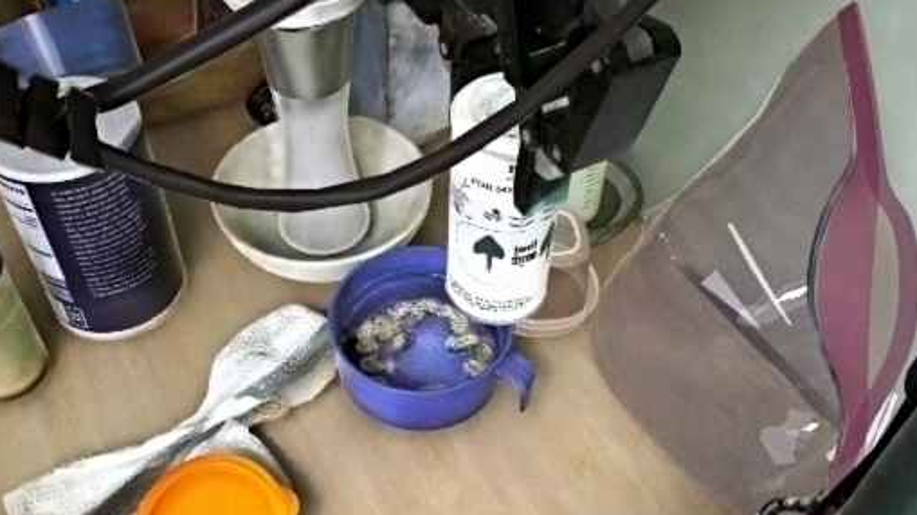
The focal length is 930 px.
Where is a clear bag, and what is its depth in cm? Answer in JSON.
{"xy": [735, 389], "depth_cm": 45.4}
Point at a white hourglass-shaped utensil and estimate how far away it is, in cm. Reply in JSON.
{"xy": [298, 85], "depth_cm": 51.8}
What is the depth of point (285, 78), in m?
0.516
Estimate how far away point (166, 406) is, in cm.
54.8
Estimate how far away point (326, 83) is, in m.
0.521
